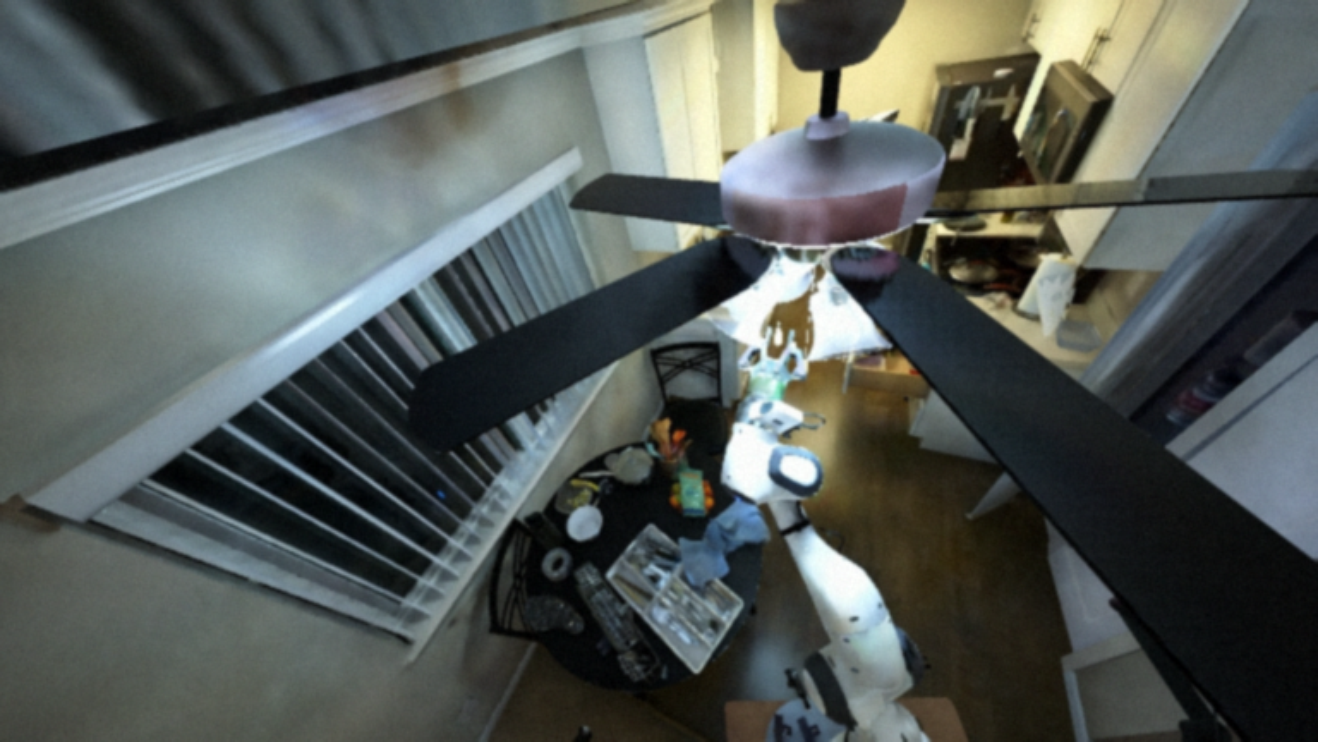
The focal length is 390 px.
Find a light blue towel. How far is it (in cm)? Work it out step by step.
Position in the image: (704, 560)
Endpoints: (684, 568), (763, 516)
Span in the image = sqrt((763 - 684)^2 + (568 - 516)^2) = 95 px
Actual span ≈ 41.0 cm
Depth = focal length * actual span / span in the image = 390 * 41.0 / 95 = 168.3 cm
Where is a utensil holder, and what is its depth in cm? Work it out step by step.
Position in the image: (673, 456)
Endpoints: (652, 423), (684, 467)
Span in the image = sqrt((684 - 652)^2 + (467 - 423)^2) = 54 px
Actual span ≈ 26.3 cm
Depth = focal length * actual span / span in the image = 390 * 26.3 / 54 = 189.9 cm
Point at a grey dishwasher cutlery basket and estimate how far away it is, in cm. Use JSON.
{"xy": [592, 600], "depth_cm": 149.2}
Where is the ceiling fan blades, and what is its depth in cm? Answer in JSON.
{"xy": [1068, 454], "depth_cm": 29.7}
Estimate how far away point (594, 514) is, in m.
1.842
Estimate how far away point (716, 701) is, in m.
1.866
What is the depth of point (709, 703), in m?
1.866
